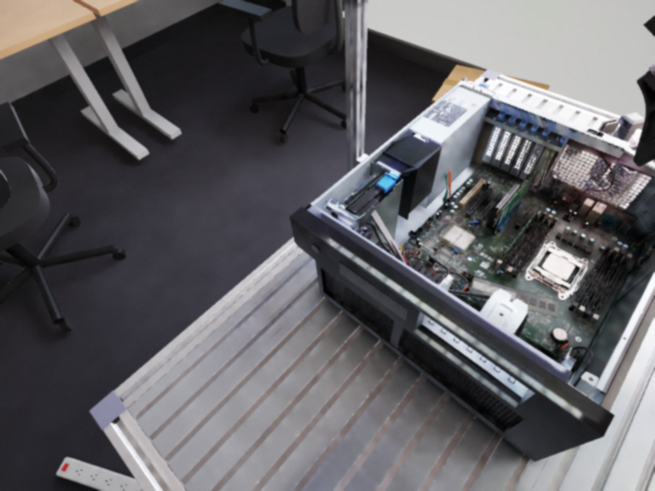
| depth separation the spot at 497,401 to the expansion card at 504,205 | 17.7 centimetres |
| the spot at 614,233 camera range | 68.4 centimetres |
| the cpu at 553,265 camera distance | 64.3 centimetres |
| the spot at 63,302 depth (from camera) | 166.8 centimetres |
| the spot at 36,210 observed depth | 133.1 centimetres |
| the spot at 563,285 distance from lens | 61.9 centimetres |
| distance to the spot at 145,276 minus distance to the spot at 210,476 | 120.1 centimetres |
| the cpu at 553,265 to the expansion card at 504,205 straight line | 12.8 centimetres |
